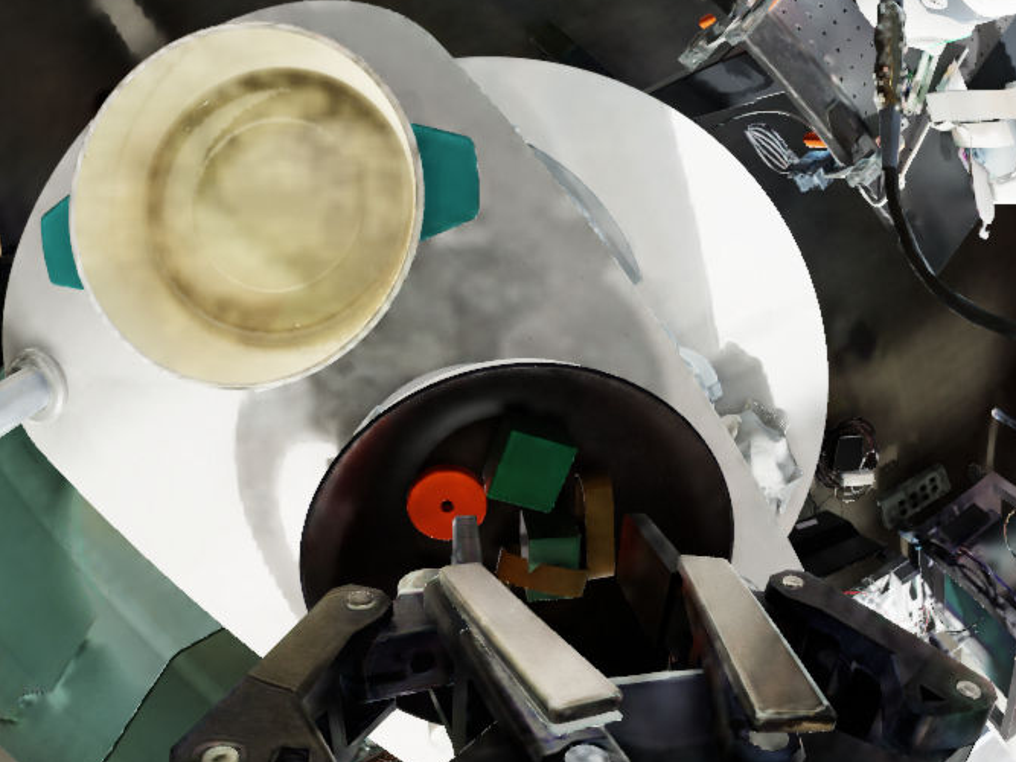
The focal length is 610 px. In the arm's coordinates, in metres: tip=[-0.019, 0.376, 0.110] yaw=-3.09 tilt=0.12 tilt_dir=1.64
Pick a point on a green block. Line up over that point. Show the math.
Green block: at (514, 473)
Spot straight below the gripper: (515, 439)
Error right in the image ≈ 0.000 m
Error up in the image ≈ -0.015 m
Image right, in the arm's axes = (cos(yaw), sin(yaw)) = (cos(-3.09), sin(-3.09)) = (-0.999, -0.052)
Image up, in the arm's axes = (-sin(yaw), cos(yaw)) = (0.052, -0.999)
Move = error right × image right + error up × image up = 0.000 × (-0.999, -0.052) + (-0.015) × (0.052, -0.999) = (-0.001, 0.015) m
New position = tip + move = (-0.019, 0.376) + (-0.001, 0.015) = (-0.020, 0.391) m
Distance to move = √((-0.001)² + 0.015²) = 0.015 m
Lined up before moving (within 0.02 m)? 0.015 < 0.02, so yes
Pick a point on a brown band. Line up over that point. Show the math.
Brown band: at (576, 579)
Spot straight below the gripper: (515, 439)
Error right in the image ≈ 0.030 m
Error up in the image ≈ -0.063 m
Image right, in the arm's axes = (cos(yaw), sin(yaw)) = (cos(-3.09), sin(-3.09)) = (-0.999, -0.052)
Image up, in the arm's axes = (-sin(yaw), cos(yaw)) = (0.052, -0.999)
Move = error right × image right + error up × image up = 0.030 × (-0.999, -0.052) + (-0.063) × (0.052, -0.999) = (-0.033, 0.061) m
New position = tip + move = (-0.019, 0.376) + (-0.033, 0.061) = (-0.052, 0.437) m
Distance to move = √((-0.033)² + 0.061²) = 0.069 m
Lined up before moving (within 0.02 m)? 0.069 ≥ 0.02, so no
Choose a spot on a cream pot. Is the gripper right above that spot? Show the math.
Cream pot: at (256, 262)
Spot straight below the gripper: (515, 439)
Error right in the image ≈ -0.108 m
Error up in the image ≈ 0.070 m
Image right, in the arm's axes = (cos(yaw), sin(yaw)) = (cos(-3.09), sin(-3.09)) = (-0.999, -0.052)
Image up, in the arm's axes = (-sin(yaw), cos(yaw)) = (0.052, -0.999)
Move = error right × image right + error up × image up = -0.108 × (-0.999, -0.052) + 0.070 × (0.052, -0.999) = (0.112, -0.064) m
New position = tip + move = (-0.019, 0.376) + (0.112, -0.064) = (0.093, 0.312) m
Distance to move = √(0.112² + (-0.064)²) = 0.129 m
Lined up (within 0.02 m)? 0.129 ≥ 0.02, so no
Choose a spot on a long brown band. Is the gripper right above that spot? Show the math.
Long brown band: at (599, 543)
Spot straight below the gripper: (515, 439)
Error right in the image ≈ 0.041 m
Error up in the image ≈ -0.051 m
Image right, in the arm's axes = (cos(yaw), sin(yaw)) = (cos(-3.09), sin(-3.09)) = (-0.999, -0.052)
Image up, in the arm's axes = (-sin(yaw), cos(yaw)) = (0.052, -0.999)
Move = error right × image right + error up × image up = 0.041 × (-0.999, -0.052) + (-0.051) × (0.052, -0.999) = (-0.044, 0.049) m
New position = tip + move = (-0.019, 0.376) + (-0.044, 0.049) = (-0.063, 0.425) m
Distance to move = √((-0.044)² + 0.049²) = 0.066 m
Lined up (within 0.02 m)? 0.066 ≥ 0.02, so no
